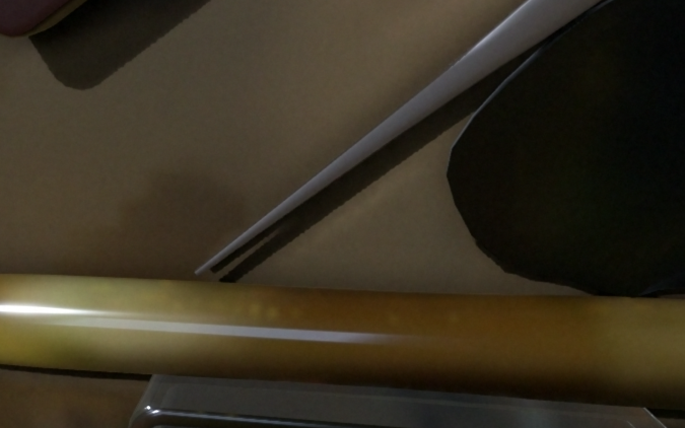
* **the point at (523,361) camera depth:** 11.5 centimeters
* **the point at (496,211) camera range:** 11.7 centimeters
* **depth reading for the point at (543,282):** 12.7 centimeters
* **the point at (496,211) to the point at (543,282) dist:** 1.6 centimeters
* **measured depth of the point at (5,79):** 11.3 centimeters
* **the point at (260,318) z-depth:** 11.4 centimeters
